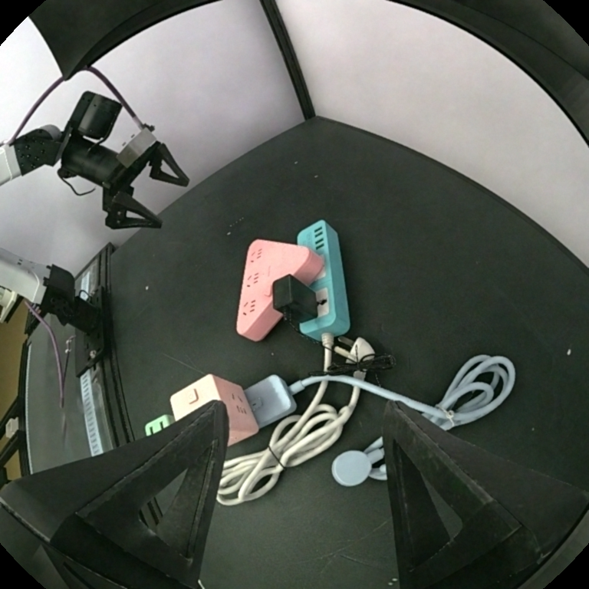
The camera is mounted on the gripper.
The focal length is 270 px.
<question>From where the camera sits, does the light blue power strip @ x=275, y=403 lie nearer than the spot at x=489, y=185? (yes/no)</question>
<answer>Yes.</answer>
<question>Is the black plug @ x=286, y=297 nearer to the camera than the spot at x=347, y=163, or the other way round?</question>
<answer>The black plug @ x=286, y=297.</answer>
<question>Say which is more distant from the camera: the spot at x=218, y=416 or the spot at x=223, y=554.</question>
<answer>The spot at x=223, y=554.</answer>
<question>What is the depth value of the white coiled cord @ x=316, y=398? A rough figure will do.</question>
<answer>Approx. 27cm.</answer>
<question>Out of the teal power strip @ x=327, y=324 and the spot at x=223, y=310, which one is the farther away?</question>
<answer>The spot at x=223, y=310.</answer>
<question>Camera distance of the spot at x=137, y=99? A rough figure will do.</question>
<answer>Approx. 45cm.</answer>
<question>From where this photo was taken, how far away is the spot at x=53, y=379? A rough figure will do.</question>
<answer>Approx. 45cm.</answer>
